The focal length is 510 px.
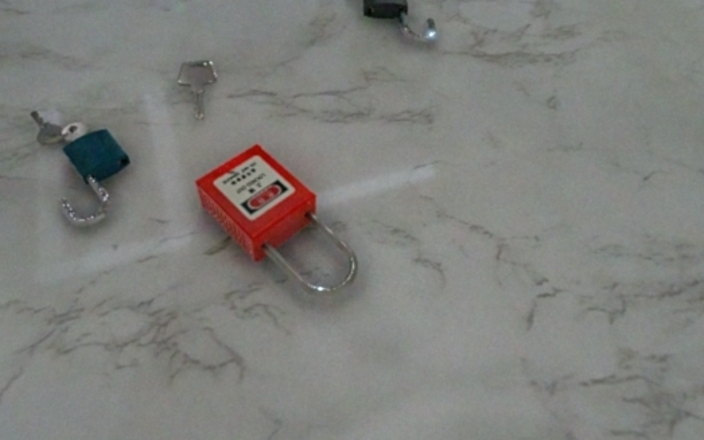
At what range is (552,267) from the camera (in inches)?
9.93

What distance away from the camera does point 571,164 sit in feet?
0.959

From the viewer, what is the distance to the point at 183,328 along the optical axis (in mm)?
219

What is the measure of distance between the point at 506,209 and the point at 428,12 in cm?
18.0

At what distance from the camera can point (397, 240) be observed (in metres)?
0.253

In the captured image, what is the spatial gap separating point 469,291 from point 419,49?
0.600 feet

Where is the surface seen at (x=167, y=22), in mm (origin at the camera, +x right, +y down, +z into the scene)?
(-128, -138, 338)

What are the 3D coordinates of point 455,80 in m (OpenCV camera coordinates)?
(0.067, -0.093, 0.327)

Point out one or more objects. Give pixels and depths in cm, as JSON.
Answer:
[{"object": "small blue padlock", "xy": [90, 158], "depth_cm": 25.2}, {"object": "red padlock", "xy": [273, 197], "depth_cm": 23.6}]

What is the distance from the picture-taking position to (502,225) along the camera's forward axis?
26.4cm

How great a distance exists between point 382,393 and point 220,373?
0.067 metres

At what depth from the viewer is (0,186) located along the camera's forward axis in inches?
9.90

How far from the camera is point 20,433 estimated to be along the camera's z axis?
0.625 ft

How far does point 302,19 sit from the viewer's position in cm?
35.2

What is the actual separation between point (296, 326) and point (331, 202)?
7.0 cm
